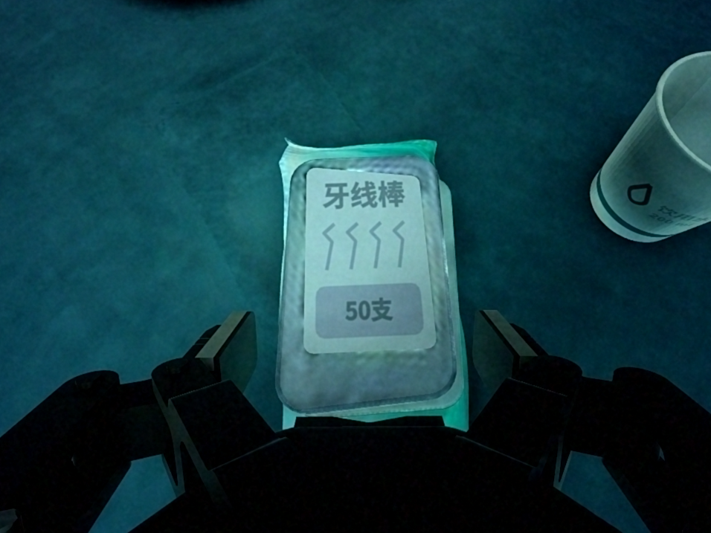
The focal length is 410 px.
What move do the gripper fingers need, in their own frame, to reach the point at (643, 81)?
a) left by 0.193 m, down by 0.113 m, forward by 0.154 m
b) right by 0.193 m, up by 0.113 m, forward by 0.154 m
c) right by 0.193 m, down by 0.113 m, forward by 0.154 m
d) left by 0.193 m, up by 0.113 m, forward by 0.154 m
b) right by 0.193 m, up by 0.113 m, forward by 0.154 m

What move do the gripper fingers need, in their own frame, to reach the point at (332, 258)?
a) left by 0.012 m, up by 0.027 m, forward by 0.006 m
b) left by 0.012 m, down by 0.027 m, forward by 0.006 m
a) left by 0.012 m, up by 0.027 m, forward by 0.006 m

